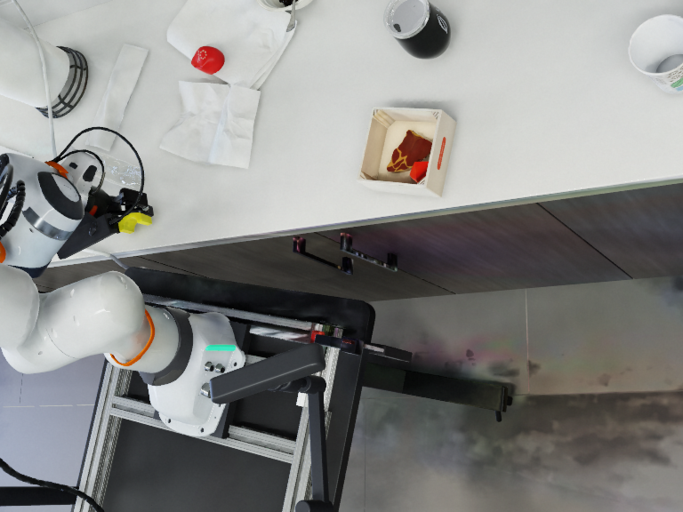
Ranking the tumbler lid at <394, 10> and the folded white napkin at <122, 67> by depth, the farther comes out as the folded white napkin.
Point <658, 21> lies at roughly 4.2 feet from the camera.
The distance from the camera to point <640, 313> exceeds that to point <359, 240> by 1.2 feet.
